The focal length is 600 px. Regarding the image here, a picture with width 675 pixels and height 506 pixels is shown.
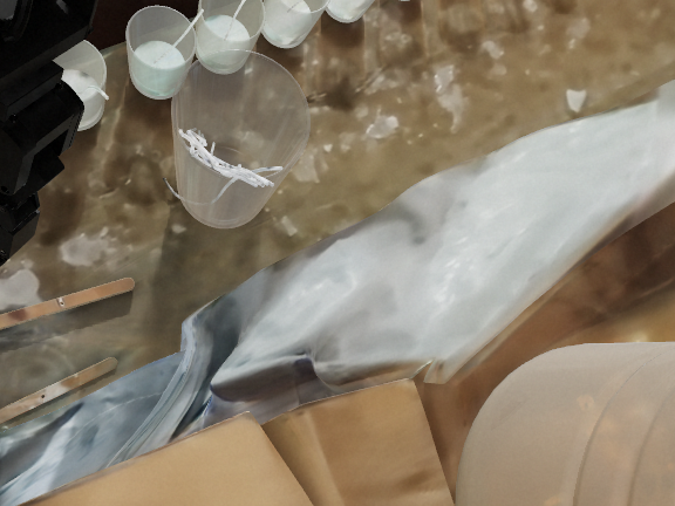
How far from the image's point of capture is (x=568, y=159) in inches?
21.01

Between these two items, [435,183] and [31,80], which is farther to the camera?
[435,183]

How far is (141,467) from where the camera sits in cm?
32.9

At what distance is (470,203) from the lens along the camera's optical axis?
0.497 m

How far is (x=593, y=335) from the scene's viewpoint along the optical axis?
50.0 centimetres

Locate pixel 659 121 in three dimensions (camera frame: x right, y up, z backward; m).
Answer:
(0.298, 0.122, -0.575)

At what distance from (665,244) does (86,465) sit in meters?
0.506

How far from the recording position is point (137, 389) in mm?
503

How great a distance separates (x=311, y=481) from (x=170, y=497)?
0.088 meters

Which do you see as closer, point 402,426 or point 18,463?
point 402,426

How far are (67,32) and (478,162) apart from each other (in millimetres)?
329

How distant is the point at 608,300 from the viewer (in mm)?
505

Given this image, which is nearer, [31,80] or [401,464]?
[31,80]

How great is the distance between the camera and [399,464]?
0.396 m

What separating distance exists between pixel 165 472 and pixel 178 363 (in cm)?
18.6

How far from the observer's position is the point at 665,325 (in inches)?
21.12

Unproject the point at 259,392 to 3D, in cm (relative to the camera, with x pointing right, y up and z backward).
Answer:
(-5.3, -9.5, -40.6)

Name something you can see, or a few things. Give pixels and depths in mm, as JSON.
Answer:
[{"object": "brown wooden wick holder", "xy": [111, 362], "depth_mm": 505}, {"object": "grey plastic sheet", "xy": [4, 465], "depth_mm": 455}]
